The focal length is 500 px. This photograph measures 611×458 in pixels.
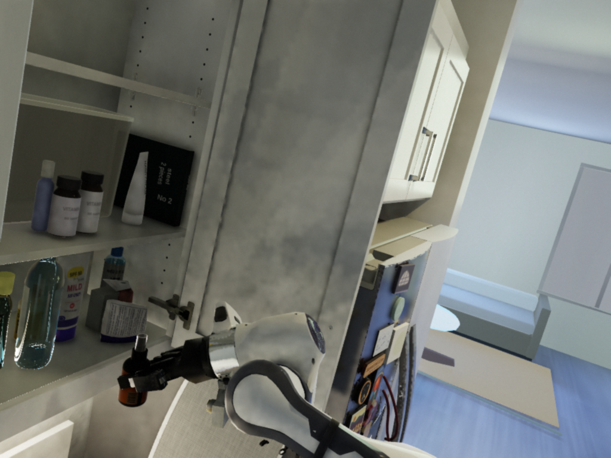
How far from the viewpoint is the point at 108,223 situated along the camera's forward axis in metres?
1.031

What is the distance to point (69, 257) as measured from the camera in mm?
996

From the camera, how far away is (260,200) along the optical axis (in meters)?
1.030

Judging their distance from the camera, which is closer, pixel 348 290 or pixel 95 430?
pixel 348 290

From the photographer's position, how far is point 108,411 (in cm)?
136.7

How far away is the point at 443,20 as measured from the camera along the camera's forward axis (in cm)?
121.8

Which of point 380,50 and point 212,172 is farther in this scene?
point 212,172

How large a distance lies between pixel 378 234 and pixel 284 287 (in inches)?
17.74

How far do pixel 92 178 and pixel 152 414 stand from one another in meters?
0.688

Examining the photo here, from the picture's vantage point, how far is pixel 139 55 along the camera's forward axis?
1.164m

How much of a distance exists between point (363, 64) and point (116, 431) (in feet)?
3.746

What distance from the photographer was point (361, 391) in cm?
106.5

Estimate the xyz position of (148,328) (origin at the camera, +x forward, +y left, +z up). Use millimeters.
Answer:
(1180, 369, -234)

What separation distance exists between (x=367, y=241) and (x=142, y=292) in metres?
0.598

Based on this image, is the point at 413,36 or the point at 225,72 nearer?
the point at 413,36

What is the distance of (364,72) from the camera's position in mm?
917

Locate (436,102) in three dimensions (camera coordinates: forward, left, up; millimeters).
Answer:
(1430, -374, 362)
